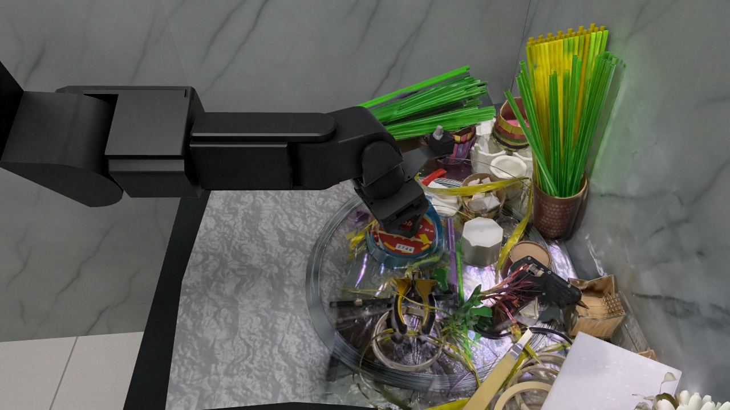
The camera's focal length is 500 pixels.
Taking depth into account, the spot at pixel (x=596, y=373) and the white octagonal block near (x=482, y=249) are 22.2 centimetres apart.
The scene depth at the white octagonal block near (x=482, y=249) is 67.7 centimetres.
The brown vase near (x=562, y=213) has a depth from the camera of 68.3 centimetres.
The z-distance from the camera to the tape ring near (x=399, y=365) is 58.8 centimetres.
The depth of the spot at pixel (x=596, y=373) is 49.7 centimetres.
Checking the spot at pixel (x=467, y=361) against the spot at pixel (x=44, y=123), the farther from the camera turns out to be the spot at pixel (x=467, y=361).
The estimated depth of the spot at pixel (x=497, y=334) from the camera is 62.2 centimetres.
